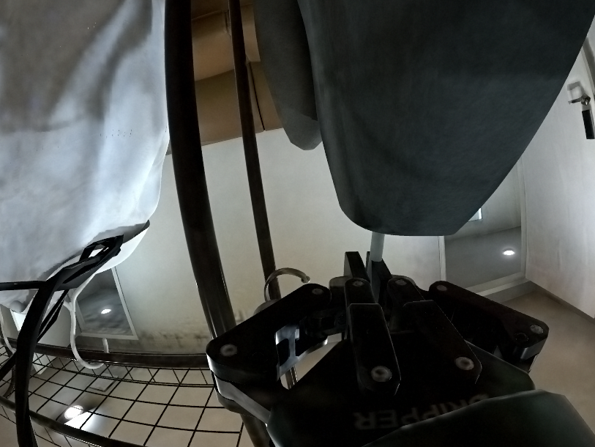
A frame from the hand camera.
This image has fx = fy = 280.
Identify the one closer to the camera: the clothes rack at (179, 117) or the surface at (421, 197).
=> The surface at (421, 197).
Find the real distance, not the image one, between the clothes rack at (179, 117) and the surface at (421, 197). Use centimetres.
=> Approximately 14.1 cm.
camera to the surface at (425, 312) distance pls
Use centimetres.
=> Approximately 9.0 cm.
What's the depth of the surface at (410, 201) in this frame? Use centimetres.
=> Approximately 7.6 cm.
